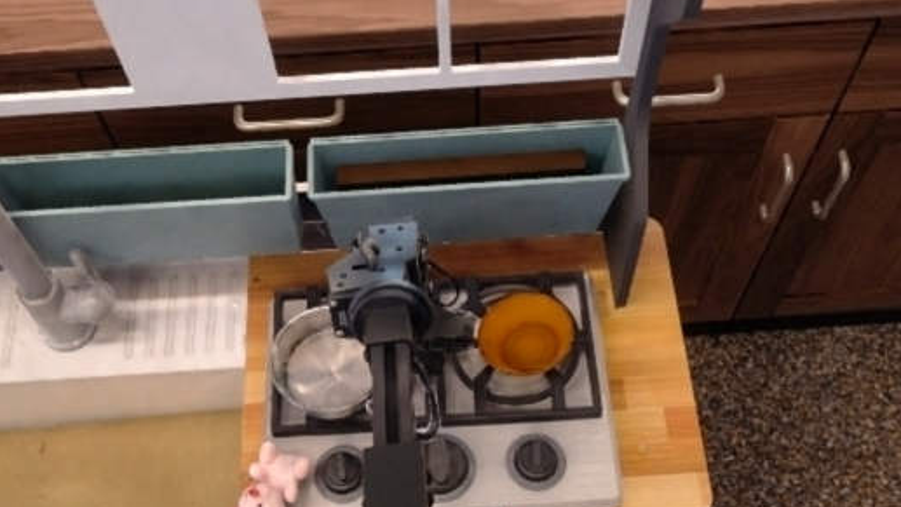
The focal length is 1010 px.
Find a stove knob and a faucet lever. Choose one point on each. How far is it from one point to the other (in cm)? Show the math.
Stove knob: at (340, 464), depth ≈ 80.6 cm
Faucet lever: at (93, 305), depth ≈ 85.5 cm
Offset in the image plane ≈ 25.0 cm
Depth offset = 85.5 - 80.6 = 4.9 cm
Straight-line distance = √(offset in the image plane² + depth offset²) = √(25.0² + 4.9²) = 25.5 cm
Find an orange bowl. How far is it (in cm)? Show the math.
Location: (525, 326)
Edge pixels: (477, 334), (573, 334)
Span in the image = 573 - 477 = 96 px
Actual span ≈ 8.0 cm
Distance from the camera = focal length · actual span / span in the image = 1010 · 8.0 / 96 = 84.2 cm
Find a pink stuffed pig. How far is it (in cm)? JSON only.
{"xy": [270, 473], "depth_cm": 80.3}
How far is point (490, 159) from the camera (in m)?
0.811
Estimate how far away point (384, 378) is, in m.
0.522
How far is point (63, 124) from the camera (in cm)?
96.0
